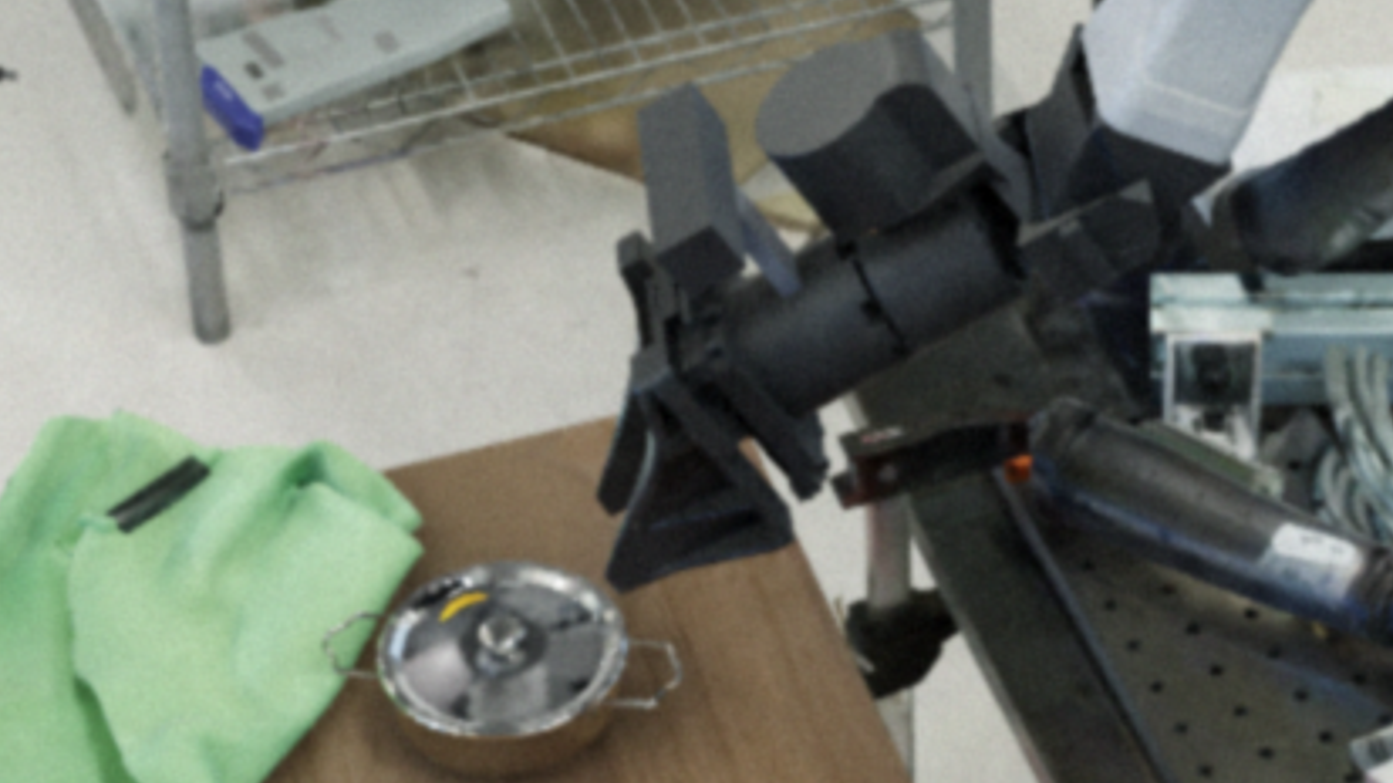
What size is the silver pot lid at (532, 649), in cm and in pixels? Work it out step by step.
Physical span ≈ 9.9 cm
Opposite edges: (377, 649), (626, 649)
Span in the image = 626 − 377 = 249 px
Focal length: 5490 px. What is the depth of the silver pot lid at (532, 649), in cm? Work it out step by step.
Distance from the camera = focal length × physical span ÷ span in the image = 5490 × 9.9 ÷ 249 = 218.3 cm
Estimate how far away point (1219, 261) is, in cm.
238.2
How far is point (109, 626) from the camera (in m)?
2.218
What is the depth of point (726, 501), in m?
2.102
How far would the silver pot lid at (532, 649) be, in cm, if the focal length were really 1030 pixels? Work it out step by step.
Distance from the camera = focal length × physical span ÷ span in the image = 1030 × 9.9 ÷ 249 = 41.0 cm
